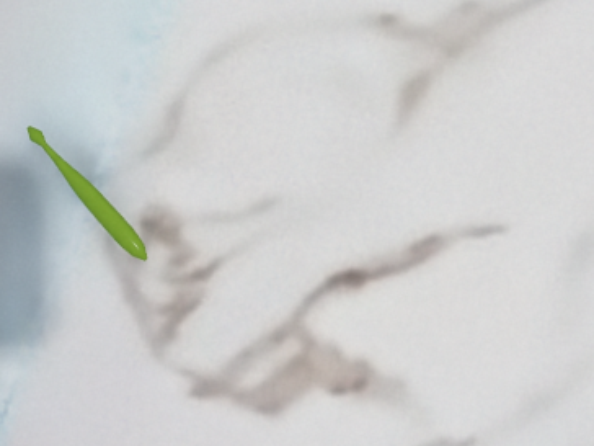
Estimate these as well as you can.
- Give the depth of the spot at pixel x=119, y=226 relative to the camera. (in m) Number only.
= 0.25
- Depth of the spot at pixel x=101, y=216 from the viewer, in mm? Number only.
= 252
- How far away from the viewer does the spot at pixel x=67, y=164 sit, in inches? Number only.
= 10
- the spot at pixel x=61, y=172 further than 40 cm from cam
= no
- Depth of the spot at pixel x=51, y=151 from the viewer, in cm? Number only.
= 25
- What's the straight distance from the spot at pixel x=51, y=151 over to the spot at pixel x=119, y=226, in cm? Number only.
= 3
